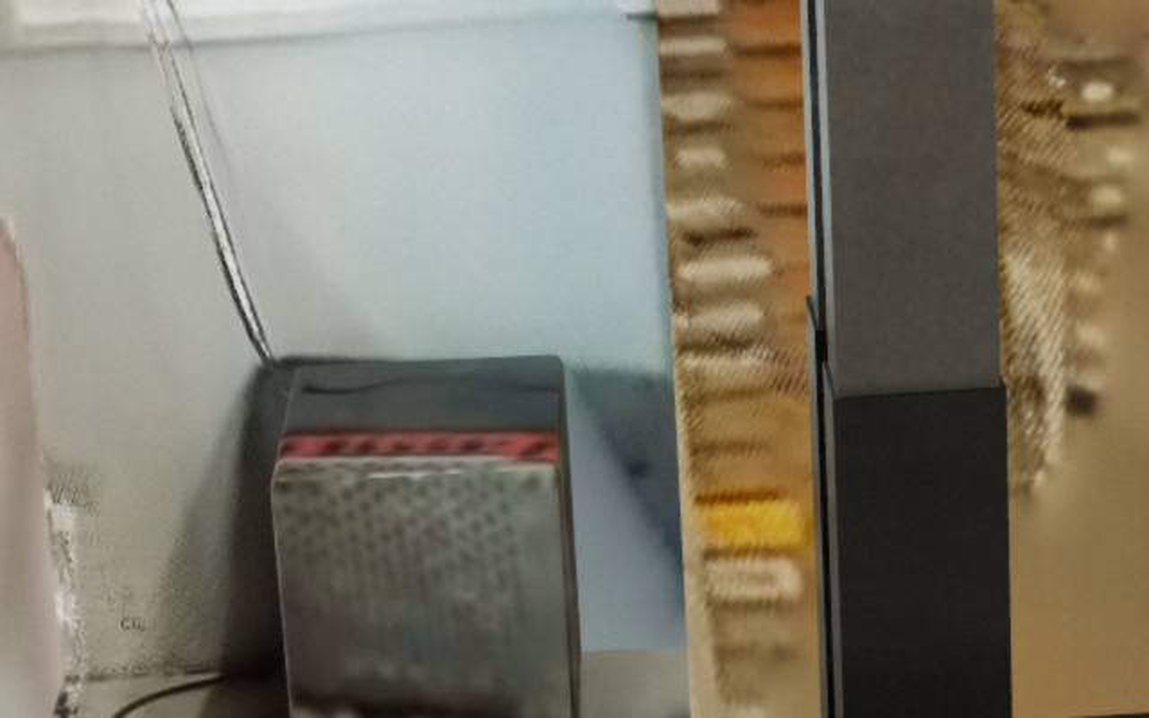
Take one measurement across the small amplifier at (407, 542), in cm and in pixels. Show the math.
Actual span: about 20.7 cm
Edge pixels: (276, 549), (574, 535)
Apparent span = sqrt((574 - 276)^2 + (549 - 535)^2) = 298 px
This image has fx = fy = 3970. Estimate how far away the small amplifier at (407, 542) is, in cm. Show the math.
Distance from the camera = focal length * actual span / apparent span = 3970 * 20.7 / 298 = 275.8 cm
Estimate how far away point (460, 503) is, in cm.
271.3
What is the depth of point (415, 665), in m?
2.756
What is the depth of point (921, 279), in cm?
180.5
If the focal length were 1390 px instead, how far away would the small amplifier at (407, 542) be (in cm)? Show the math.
Distance from the camera = focal length * actual span / apparent span = 1390 * 20.7 / 298 = 96.6 cm
